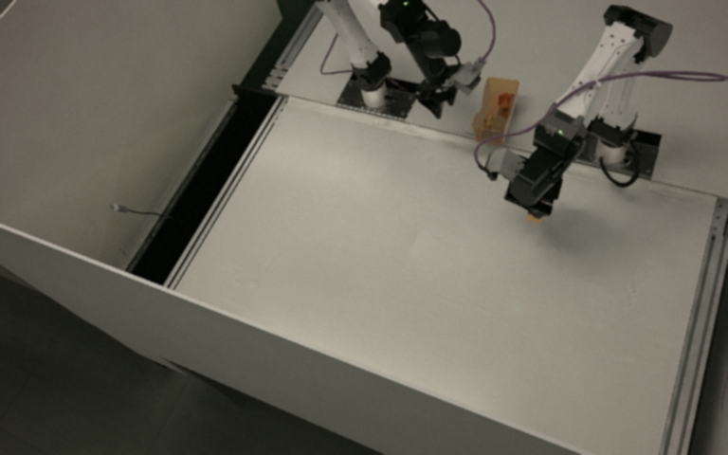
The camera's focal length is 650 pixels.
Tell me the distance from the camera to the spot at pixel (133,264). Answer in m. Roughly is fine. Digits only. 1.7
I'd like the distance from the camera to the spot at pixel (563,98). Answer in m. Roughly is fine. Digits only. 1.2
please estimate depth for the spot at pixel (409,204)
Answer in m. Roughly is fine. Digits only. 1.6
